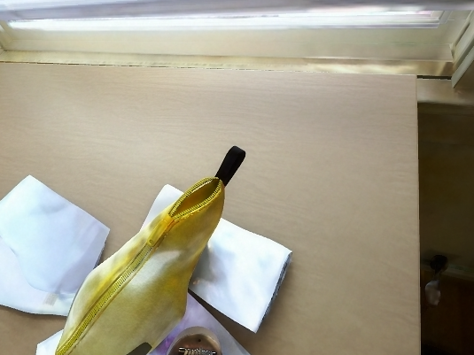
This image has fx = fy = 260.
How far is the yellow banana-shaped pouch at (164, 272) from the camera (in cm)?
23.1
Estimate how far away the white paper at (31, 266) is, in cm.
29.0
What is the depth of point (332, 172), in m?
0.29
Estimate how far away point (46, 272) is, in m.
0.29
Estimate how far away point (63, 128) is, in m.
0.42
